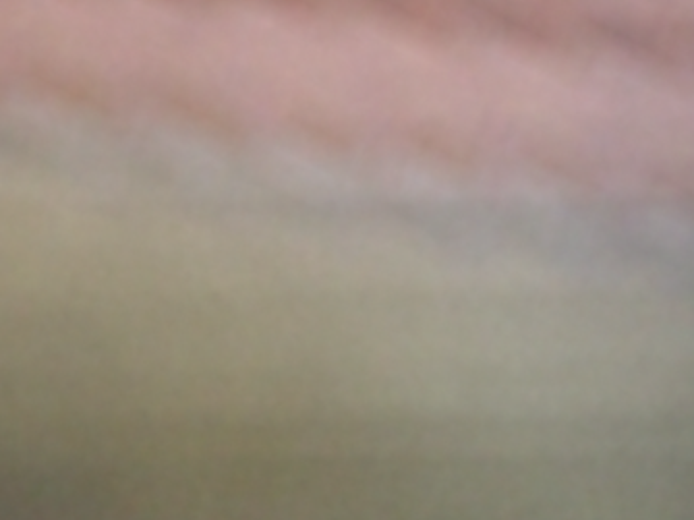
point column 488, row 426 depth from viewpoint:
8.7 centimeters
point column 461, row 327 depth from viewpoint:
8.7 centimeters
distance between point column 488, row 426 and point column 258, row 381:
1.0 centimeters
